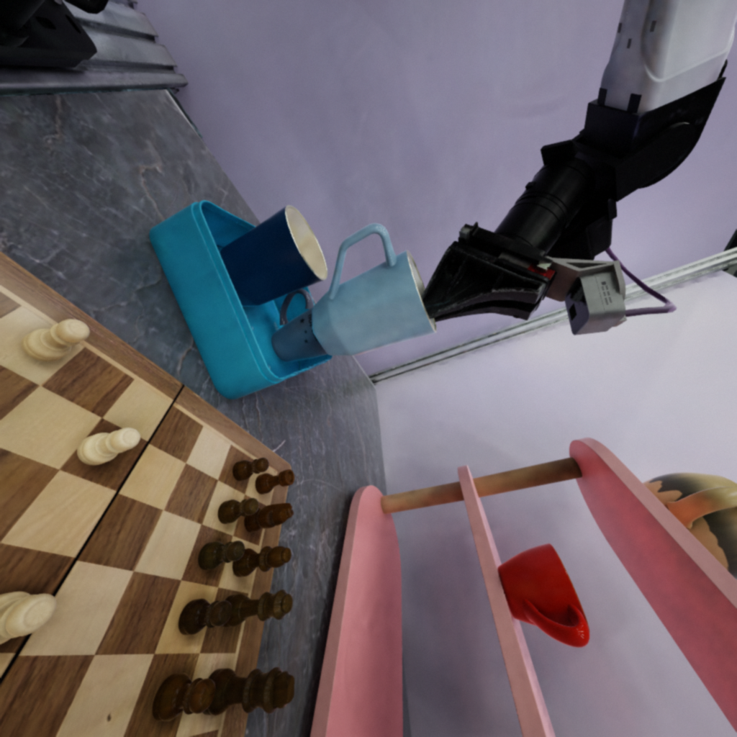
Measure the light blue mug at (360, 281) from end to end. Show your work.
True size ≈ 10.4 cm
Endpoints: (348, 236), (380, 348)
Apparent size = √((380 - 348)² + (348 - 236)²) = 116 px
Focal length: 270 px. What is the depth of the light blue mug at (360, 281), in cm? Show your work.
Depth = focal length · true size / apparent size = 270 · 10.4 / 116 = 24.2 cm
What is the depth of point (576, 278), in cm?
23.9
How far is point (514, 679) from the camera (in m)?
0.209
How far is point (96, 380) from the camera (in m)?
0.158
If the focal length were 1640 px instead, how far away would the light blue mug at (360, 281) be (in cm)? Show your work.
Depth = focal length · true size / apparent size = 1640 · 10.4 / 116 = 147.0 cm
